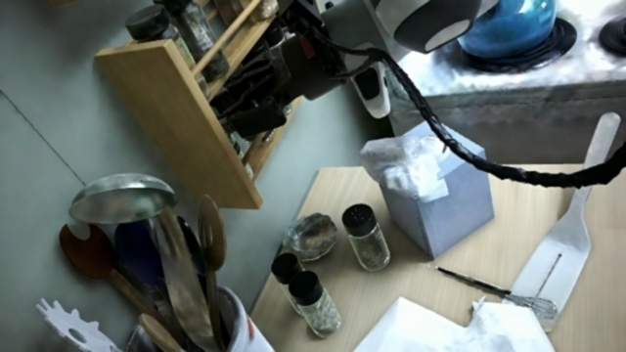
Tell me how far it is between the pulled tissue at x=386, y=164 and the ladle at x=124, y=197. A rough figure will do. Don't use digits.
thirty-four centimetres
Okay, the spatula at x=573, y=259 versus the reddish-brown spoon at x=100, y=249: which one's closer to the camera?
the reddish-brown spoon
What's the z-distance of the small scalloped dish at x=320, y=228 from the camera? A rough figure will do. Don't use digits.
eighty centimetres
camera to the spot at pixel x=491, y=171 longer than camera to the wooden spice shelf at x=160, y=94? (Y/N)
N
Report the depth value at the ladle at x=124, y=197. A rough figure will do. Don't use digits.
fifty centimetres
what depth is the slotted wooden spoon at x=209, y=215 at
A rough figure will do. Don't use digits.
fifty centimetres
Guess how far the spot at pixel x=156, y=126 is from the lens. A rough figure will do. Don't use digits.
fifty-five centimetres
